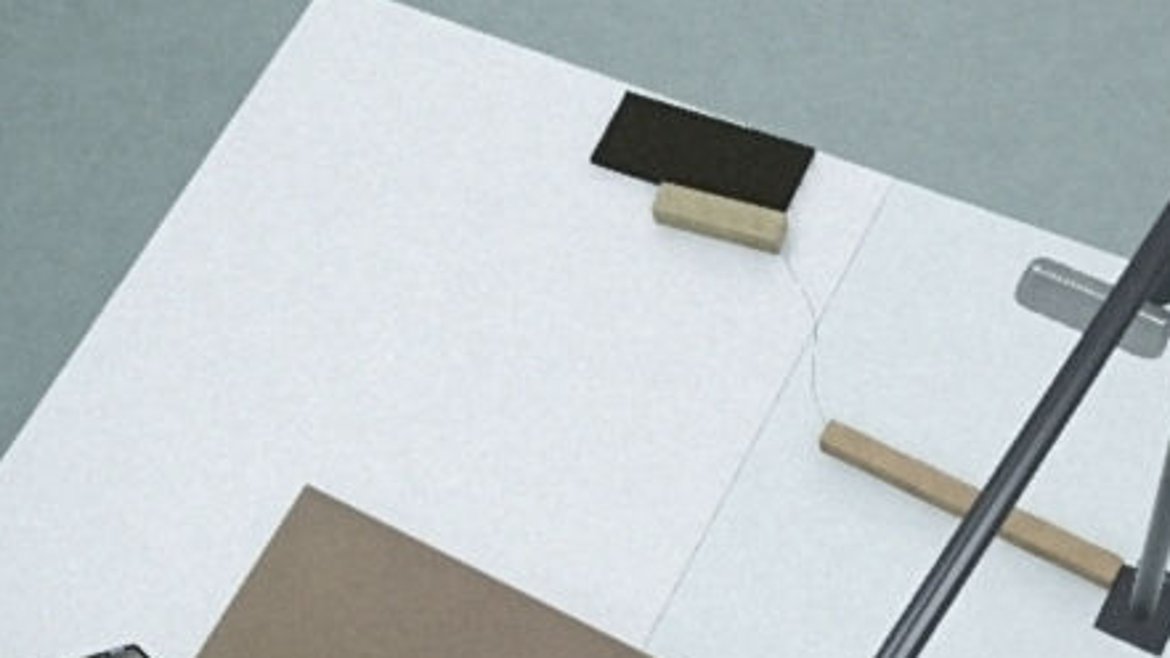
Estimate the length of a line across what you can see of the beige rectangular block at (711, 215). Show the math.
Real size ≈ 16.5 cm
Endpoints: (655, 201), (784, 235)
Size in the image = √((784 − 655)² + (235 − 201)²) = 133 px
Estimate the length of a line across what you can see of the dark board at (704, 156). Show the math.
Real size ≈ 25.7 cm
Endpoints: (608, 127), (798, 185)
Size in the image = √((798 − 608)² + (185 − 127)²) = 199 px
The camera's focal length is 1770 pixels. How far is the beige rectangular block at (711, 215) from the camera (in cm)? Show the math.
Distance = focal length × real size / size in the image = 1770 × 16.5 / 133 = 219.6 cm
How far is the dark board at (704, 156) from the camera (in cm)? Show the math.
Distance = focal length × real size / size in the image = 1770 × 25.7 / 199 = 228.6 cm
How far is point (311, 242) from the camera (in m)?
2.244
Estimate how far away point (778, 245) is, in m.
2.107
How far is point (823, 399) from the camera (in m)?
2.032
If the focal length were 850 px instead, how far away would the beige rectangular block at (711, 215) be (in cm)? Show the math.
Distance = focal length × real size / size in the image = 850 × 16.5 / 133 = 105.5 cm
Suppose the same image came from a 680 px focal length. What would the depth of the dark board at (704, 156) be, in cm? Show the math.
Distance = focal length × real size / size in the image = 680 × 25.7 / 199 = 87.8 cm
